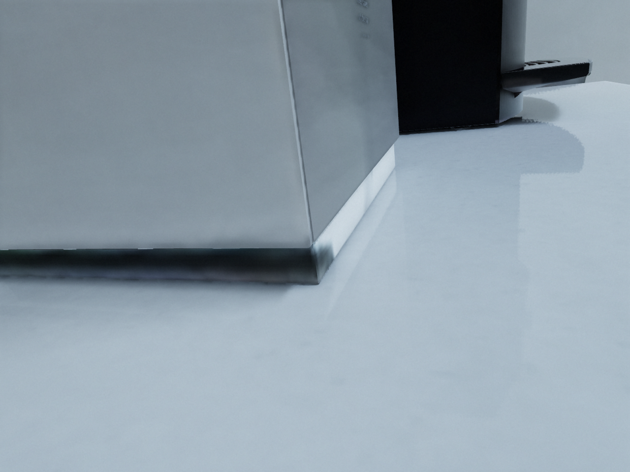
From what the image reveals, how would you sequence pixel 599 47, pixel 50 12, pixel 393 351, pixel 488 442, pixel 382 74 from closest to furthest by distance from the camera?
pixel 488 442, pixel 393 351, pixel 50 12, pixel 382 74, pixel 599 47

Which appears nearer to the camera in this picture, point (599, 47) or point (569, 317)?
point (569, 317)

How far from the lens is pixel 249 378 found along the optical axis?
0.094m

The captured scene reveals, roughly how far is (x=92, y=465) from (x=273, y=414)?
33mm

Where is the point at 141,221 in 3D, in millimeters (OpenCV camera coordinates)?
(-54, -4, 135)

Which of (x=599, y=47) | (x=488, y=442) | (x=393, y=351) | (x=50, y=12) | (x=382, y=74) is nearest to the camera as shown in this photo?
(x=488, y=442)

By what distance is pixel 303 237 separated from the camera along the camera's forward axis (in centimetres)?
12.0

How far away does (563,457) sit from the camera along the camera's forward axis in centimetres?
6.7

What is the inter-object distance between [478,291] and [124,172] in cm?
10.7

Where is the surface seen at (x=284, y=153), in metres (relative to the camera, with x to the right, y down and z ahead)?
(-0.008, -0.021, 0.113)

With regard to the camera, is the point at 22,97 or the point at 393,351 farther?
the point at 22,97

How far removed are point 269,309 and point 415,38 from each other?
1.054ft

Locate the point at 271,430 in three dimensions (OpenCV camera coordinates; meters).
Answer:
(-0.008, 0.036, 0.079)

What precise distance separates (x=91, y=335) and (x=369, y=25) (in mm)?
162

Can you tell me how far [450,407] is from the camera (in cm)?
7.9

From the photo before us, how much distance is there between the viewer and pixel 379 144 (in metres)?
0.210

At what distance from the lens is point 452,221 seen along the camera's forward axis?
0.169 m

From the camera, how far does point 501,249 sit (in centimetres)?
14.0

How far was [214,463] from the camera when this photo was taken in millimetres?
74

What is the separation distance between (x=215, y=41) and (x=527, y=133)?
285mm

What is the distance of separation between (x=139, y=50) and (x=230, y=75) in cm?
2.7

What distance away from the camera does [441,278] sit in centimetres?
12.6

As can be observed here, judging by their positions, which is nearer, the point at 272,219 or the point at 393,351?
the point at 393,351
